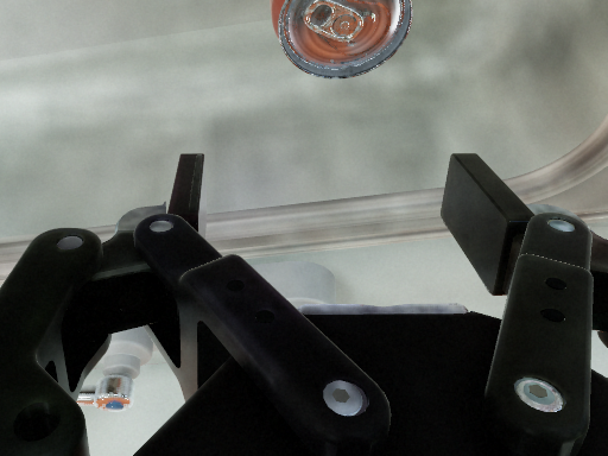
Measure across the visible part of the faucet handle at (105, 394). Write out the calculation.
Real span ≈ 2.0 cm
Opposite edges: (105, 376), (105, 410)
Span in the image = 410 - 376 = 34 px
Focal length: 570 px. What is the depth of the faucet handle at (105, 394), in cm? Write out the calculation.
Distance = focal length · real span / span in the image = 570 · 2.0 / 34 = 33.5 cm
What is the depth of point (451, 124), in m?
0.320
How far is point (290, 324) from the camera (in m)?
0.085
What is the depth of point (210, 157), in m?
0.335
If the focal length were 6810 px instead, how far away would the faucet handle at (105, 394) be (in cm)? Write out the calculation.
Distance = focal length · real span / span in the image = 6810 · 2.0 / 34 = 400.6 cm
